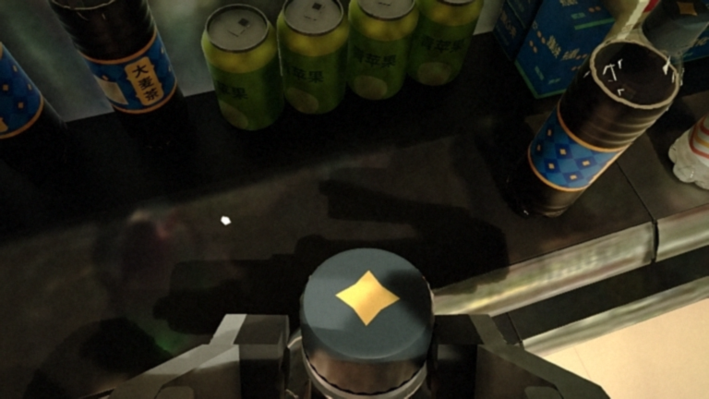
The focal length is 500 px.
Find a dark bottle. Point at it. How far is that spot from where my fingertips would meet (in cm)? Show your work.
Where the fingertips would meet: at (357, 338), depth ≈ 12.4 cm
Dark bottle: at (567, 158), depth ≈ 39.2 cm
Ahead = object depth − fingertip depth = 39.2 − 12.4 = 26.8 cm
Right of the fingertips ≈ 16.5 cm
Down from the fingertips ≈ -6.7 cm
Straight-line distance = √(ahead² + right² + down²) = √(26.8² + 16.5² + (-6.7)²) = 32.2 cm
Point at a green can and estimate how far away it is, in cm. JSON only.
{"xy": [300, 36], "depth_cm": 43.6}
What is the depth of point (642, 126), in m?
0.346
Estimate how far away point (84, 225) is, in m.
0.463
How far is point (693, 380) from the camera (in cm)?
105.0
